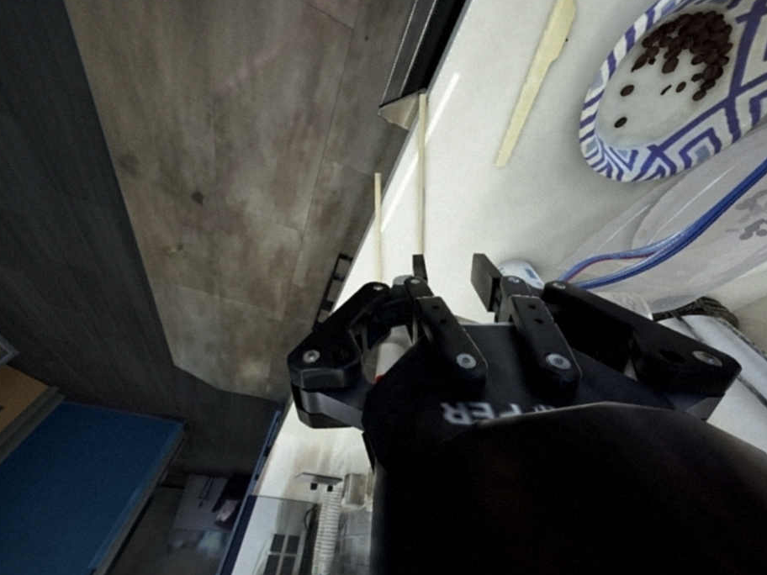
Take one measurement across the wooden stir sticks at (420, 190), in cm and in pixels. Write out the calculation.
Physical span ≈ 18.7 cm
Edge pixels: (419, 252), (423, 94)
Apparent span = √((423 - 419)² + (252 - 94)²) = 158 px
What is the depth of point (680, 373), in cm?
7.1
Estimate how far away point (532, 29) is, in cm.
20.7
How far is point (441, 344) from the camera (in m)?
0.077
